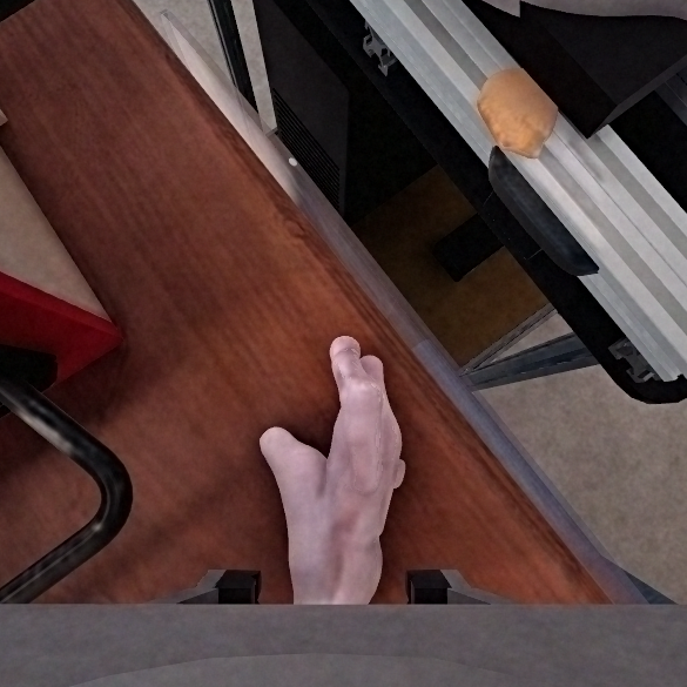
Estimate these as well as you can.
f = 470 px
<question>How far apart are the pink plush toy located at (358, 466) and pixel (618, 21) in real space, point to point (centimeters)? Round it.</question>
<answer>~17cm</answer>
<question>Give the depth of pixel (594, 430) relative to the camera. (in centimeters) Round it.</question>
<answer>~83cm</answer>
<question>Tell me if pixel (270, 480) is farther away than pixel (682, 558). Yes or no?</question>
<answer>no</answer>
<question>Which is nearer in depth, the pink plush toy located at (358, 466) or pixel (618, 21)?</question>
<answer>the pink plush toy located at (358, 466)</answer>
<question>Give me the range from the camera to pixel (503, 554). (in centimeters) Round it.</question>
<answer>~16cm</answer>
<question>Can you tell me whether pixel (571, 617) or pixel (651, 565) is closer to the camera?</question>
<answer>pixel (571, 617)</answer>
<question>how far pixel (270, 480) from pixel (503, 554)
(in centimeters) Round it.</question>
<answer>~8cm</answer>
